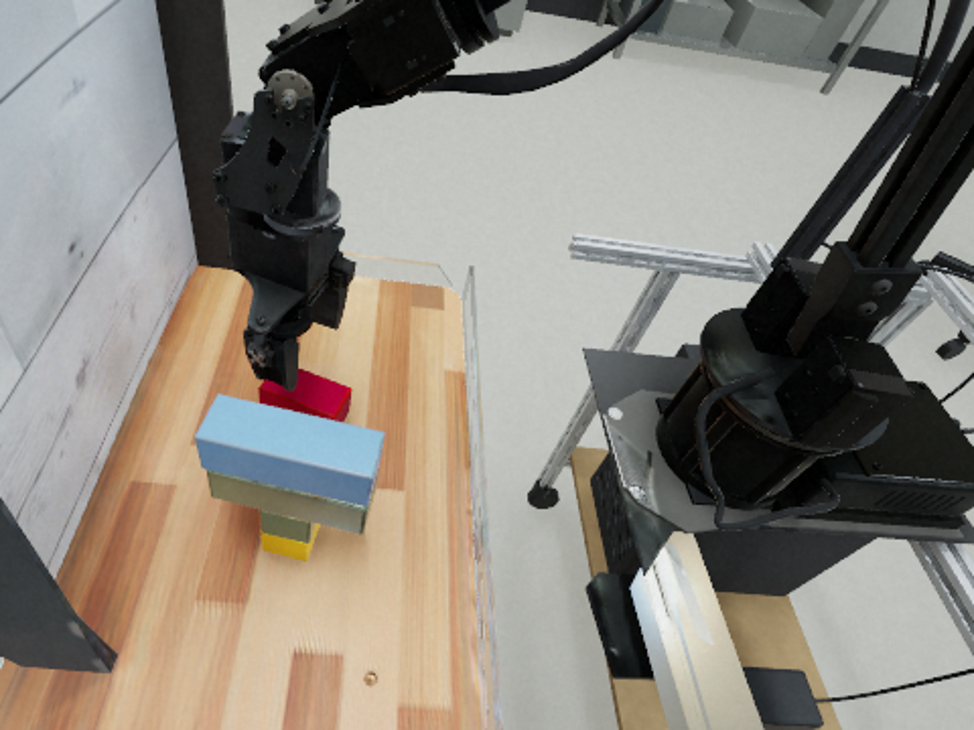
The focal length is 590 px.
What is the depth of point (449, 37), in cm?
20.7
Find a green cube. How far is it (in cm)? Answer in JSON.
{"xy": [303, 532], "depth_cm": 33.9}
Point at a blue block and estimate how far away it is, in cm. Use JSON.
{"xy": [297, 463], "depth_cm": 28.7}
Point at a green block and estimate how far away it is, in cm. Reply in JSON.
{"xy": [256, 497], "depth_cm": 31.8}
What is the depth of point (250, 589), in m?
0.355
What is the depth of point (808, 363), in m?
0.317
